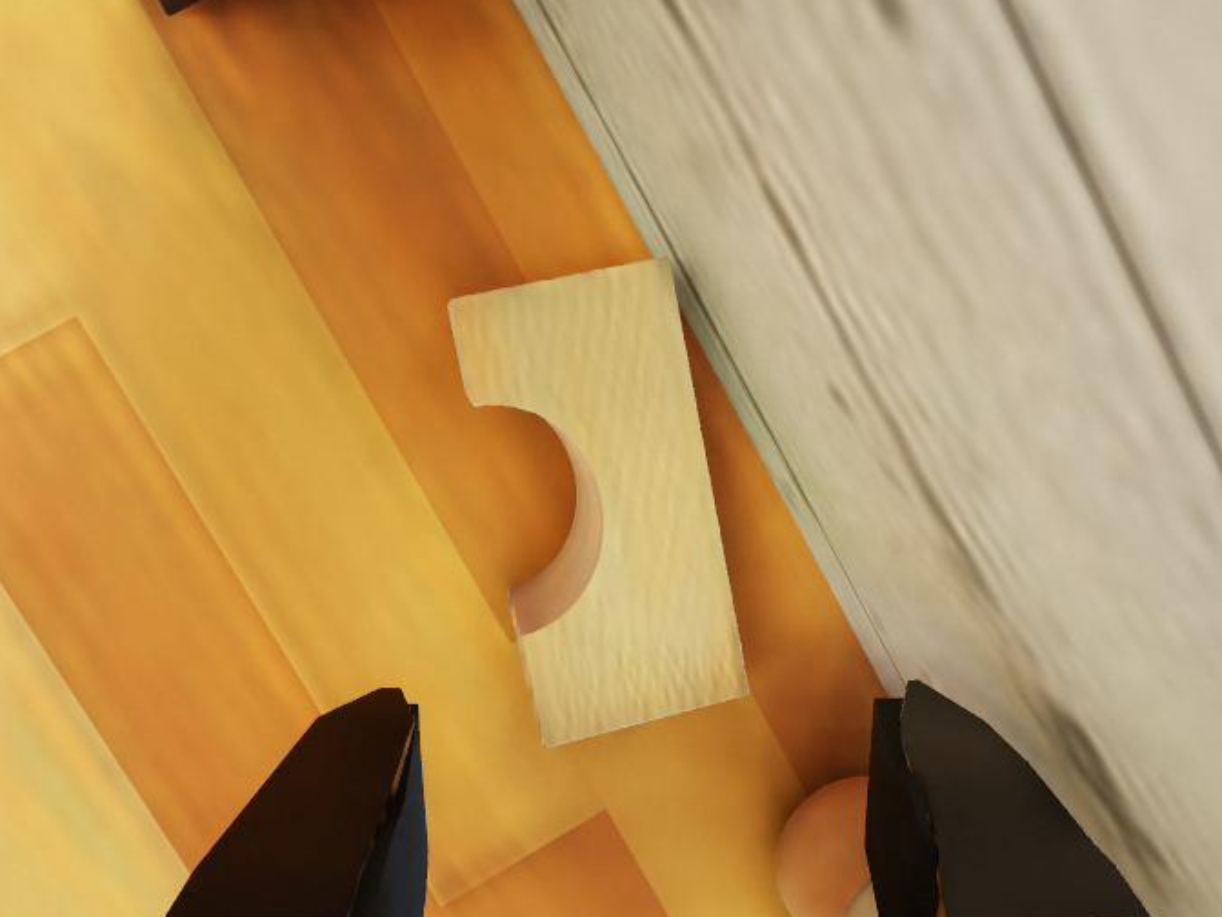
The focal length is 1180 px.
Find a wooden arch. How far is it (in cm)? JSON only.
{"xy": [613, 346], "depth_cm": 15.4}
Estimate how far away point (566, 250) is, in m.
0.181
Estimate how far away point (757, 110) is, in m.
0.107
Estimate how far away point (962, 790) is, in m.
0.116
